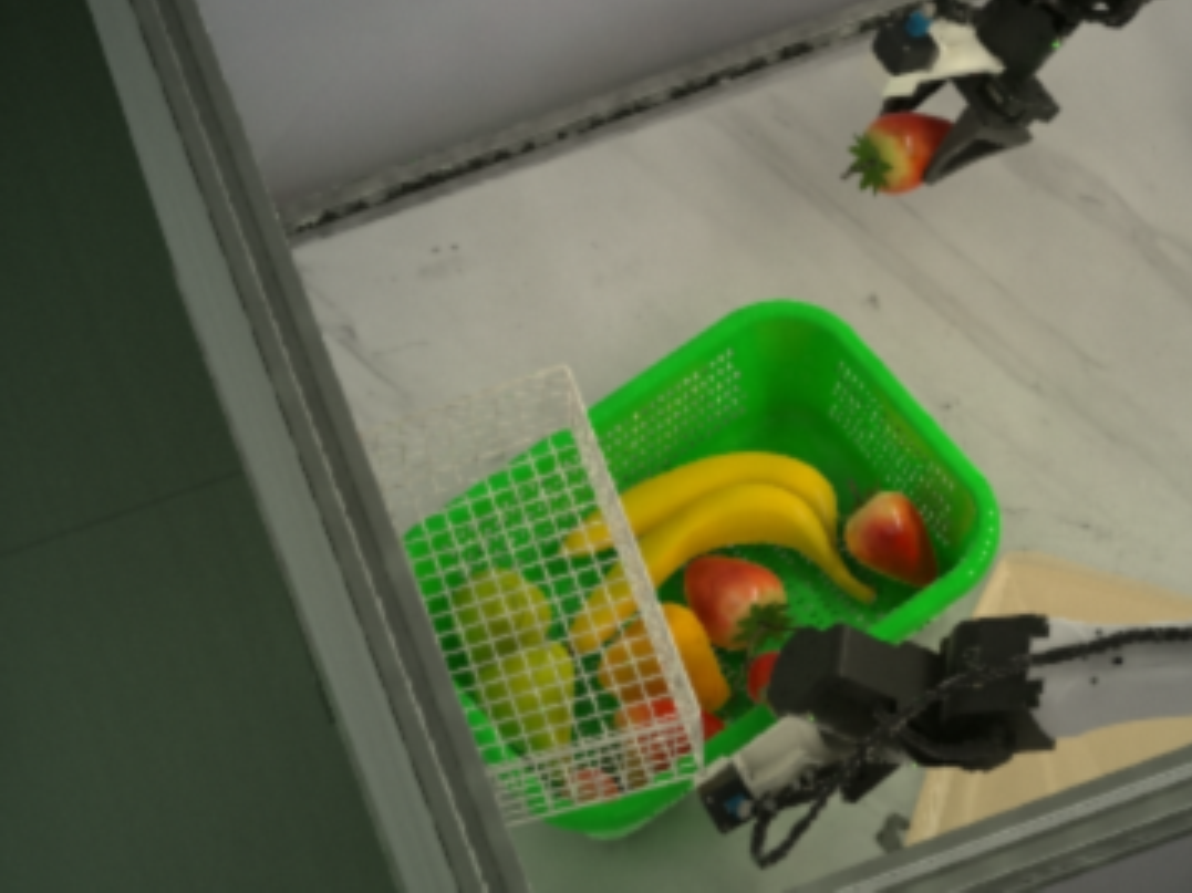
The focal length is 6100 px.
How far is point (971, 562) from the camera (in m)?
4.00
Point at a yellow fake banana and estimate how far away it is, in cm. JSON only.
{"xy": [688, 509], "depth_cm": 410.5}
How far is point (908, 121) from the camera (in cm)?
414.6
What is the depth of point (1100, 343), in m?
4.20
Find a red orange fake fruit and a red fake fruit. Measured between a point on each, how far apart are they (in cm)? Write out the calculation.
Red orange fake fruit: pixel (894, 170), depth ~ 413.9 cm
Red fake fruit: pixel (901, 529), depth ~ 406.6 cm
Offset in the image plane ~ 24.2 cm
Depth offset = 413.9 - 406.6 = 7.3 cm
Distance = sqrt(offset in the image plane**2 + depth offset**2) = sqrt(24.2**2 + 7.3**2) = 25.3 cm
